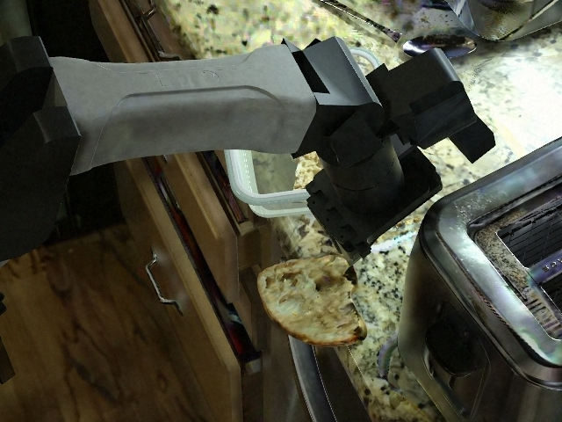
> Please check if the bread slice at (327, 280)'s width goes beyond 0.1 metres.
no
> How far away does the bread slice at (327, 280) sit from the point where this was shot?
approximately 1.23 metres
